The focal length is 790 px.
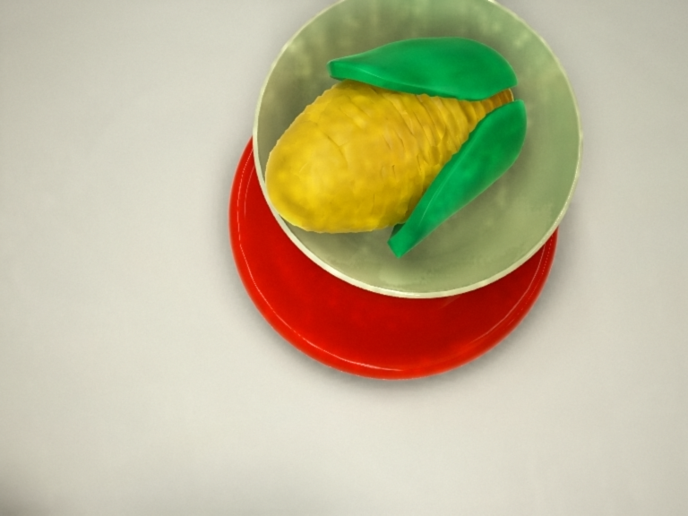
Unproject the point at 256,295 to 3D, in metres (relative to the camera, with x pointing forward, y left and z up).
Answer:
(0.218, 0.024, -0.010)

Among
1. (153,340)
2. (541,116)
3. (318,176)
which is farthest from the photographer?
(153,340)

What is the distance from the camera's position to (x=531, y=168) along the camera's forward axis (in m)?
0.212

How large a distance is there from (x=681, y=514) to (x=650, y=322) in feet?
0.176

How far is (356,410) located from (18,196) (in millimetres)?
120

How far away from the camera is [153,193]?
238mm

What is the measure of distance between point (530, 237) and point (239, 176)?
3.29 inches

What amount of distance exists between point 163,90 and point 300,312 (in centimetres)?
8.4

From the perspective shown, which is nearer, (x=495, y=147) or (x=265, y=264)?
(x=495, y=147)

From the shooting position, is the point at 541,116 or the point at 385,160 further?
the point at 541,116

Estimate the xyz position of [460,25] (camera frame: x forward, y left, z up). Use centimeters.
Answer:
(21.1, -3.1, 6.2)

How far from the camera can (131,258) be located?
0.234m

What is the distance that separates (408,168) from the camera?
0.592 feet

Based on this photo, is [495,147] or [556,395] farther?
[556,395]

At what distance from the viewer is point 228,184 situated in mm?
238

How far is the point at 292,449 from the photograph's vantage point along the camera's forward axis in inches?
8.78

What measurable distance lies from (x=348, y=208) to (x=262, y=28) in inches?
3.72

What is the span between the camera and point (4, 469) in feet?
0.734

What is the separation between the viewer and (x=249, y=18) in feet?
0.815

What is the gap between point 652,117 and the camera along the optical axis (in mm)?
240

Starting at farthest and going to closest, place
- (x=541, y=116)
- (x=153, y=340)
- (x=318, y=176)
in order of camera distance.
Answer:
(x=153, y=340) > (x=541, y=116) > (x=318, y=176)

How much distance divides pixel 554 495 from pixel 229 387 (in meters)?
0.096

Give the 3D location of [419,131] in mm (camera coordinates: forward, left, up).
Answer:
(180, -17, 29)
